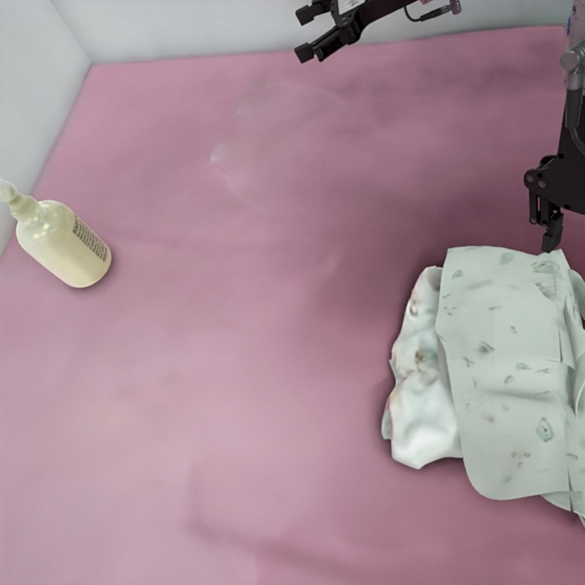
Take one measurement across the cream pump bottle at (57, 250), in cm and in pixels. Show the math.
Actual size ~ 7.3 cm
Endpoints: (43, 265), (85, 223)
Size in pixels = sqrt((85 - 43)**2 + (265 - 223)**2) = 59 px
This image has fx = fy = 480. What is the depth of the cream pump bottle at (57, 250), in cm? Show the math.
Distance = focal length * actual size / size in pixels = 480 * 7.3 / 59 = 59.4 cm
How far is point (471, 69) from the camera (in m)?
0.682
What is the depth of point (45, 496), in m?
0.532
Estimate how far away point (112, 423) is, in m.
0.554
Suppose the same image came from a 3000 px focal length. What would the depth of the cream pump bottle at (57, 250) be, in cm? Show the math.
Distance = focal length * actual size / size in pixels = 3000 * 7.3 / 59 = 371.2 cm
